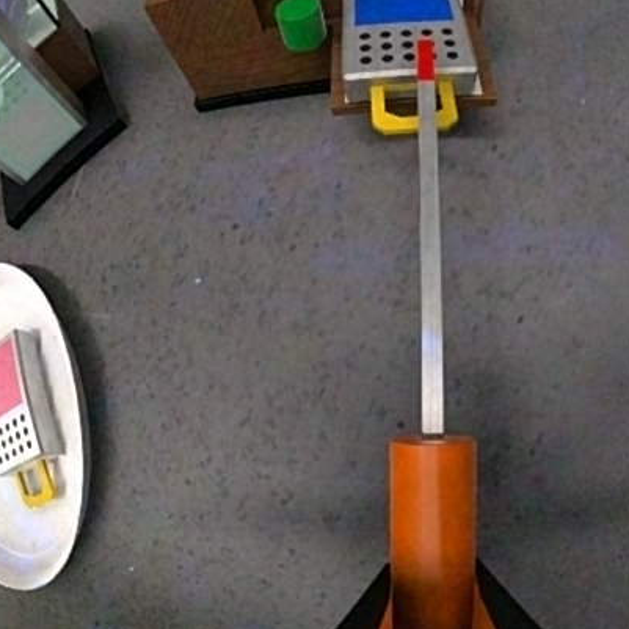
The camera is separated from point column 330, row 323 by 18.2 centimeters.
